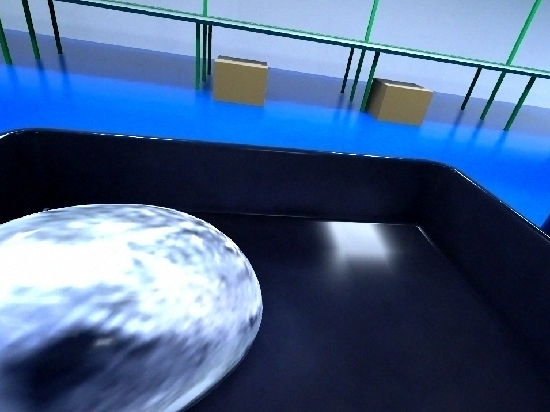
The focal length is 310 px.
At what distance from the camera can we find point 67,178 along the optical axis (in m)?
0.216

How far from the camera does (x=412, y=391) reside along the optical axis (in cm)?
13.8

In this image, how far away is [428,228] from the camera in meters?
0.247

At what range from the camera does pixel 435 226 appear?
0.241 metres

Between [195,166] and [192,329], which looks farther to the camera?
[195,166]

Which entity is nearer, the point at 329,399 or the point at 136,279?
the point at 136,279

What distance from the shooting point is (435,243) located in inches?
9.29

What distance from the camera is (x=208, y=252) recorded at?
0.112 m

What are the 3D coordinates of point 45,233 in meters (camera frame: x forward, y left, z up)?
(0.100, 0.073, -0.009)

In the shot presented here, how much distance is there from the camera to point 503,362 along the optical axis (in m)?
0.156

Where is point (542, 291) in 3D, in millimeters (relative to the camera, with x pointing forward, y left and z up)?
(160, -138, -44)

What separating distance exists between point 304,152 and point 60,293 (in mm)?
175

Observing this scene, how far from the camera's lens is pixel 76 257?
0.308 feet

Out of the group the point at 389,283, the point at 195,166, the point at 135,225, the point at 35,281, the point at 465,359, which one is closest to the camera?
the point at 35,281

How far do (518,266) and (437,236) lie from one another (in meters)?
0.064

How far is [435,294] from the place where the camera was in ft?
0.628

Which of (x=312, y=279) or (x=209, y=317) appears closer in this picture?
(x=209, y=317)

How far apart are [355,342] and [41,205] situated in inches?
8.57

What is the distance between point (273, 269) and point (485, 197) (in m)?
0.147

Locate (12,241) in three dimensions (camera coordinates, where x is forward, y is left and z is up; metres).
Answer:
(0.097, 0.081, -0.011)

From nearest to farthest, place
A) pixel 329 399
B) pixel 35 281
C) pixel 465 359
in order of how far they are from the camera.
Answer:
pixel 35 281 < pixel 329 399 < pixel 465 359

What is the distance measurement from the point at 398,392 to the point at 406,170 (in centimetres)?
15.9
